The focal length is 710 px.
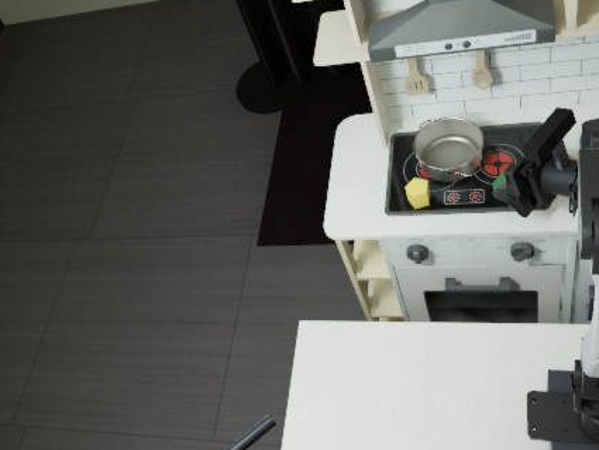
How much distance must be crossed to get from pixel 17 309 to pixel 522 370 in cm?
153.8

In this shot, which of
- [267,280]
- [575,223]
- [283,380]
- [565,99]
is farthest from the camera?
[267,280]

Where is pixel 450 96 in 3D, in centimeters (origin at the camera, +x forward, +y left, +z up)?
(134.1, -28.0, 23.9)

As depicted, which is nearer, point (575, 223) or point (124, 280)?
point (575, 223)

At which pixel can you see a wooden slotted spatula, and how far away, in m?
(412,76), 1.280 m

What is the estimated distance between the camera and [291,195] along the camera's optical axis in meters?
2.085

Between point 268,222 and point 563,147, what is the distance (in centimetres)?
110.1

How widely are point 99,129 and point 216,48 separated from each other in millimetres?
515

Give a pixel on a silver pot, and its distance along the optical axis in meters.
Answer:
(448, 155), 1.323 meters

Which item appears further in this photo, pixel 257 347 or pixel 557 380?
pixel 257 347

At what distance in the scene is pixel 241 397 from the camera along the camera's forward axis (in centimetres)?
177.3

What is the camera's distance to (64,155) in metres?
2.460

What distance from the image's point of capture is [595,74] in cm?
125.5

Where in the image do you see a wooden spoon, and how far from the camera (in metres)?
[479, 81], 1.273 metres

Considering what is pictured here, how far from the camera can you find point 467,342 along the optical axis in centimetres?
124.5

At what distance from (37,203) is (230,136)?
70.4 centimetres

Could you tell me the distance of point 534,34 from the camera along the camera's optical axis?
1.067 m

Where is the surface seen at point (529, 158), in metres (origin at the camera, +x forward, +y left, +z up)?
(1.050, -0.331, 0.096)

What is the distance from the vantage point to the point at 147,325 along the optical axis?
6.452ft

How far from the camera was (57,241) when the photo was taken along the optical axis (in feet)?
7.335
